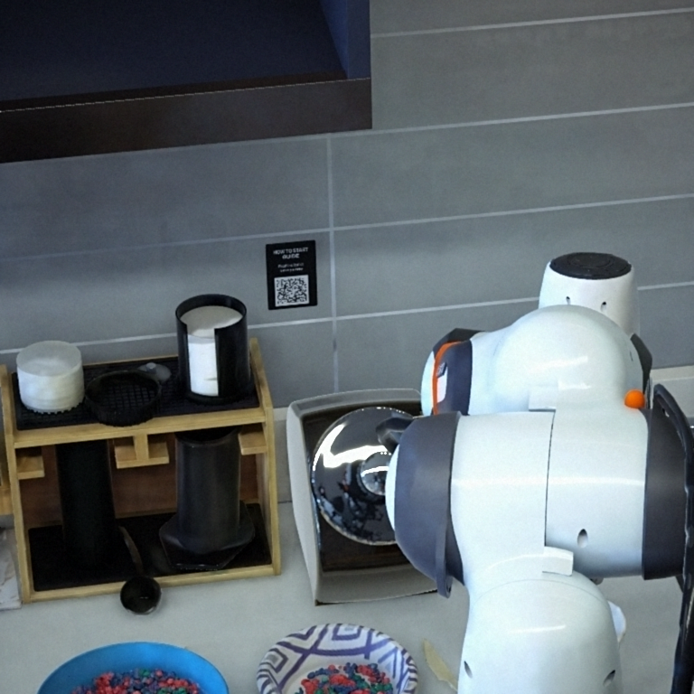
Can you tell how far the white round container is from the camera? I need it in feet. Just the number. 8.5
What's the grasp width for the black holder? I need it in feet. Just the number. 0.2
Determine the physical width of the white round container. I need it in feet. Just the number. 0.2
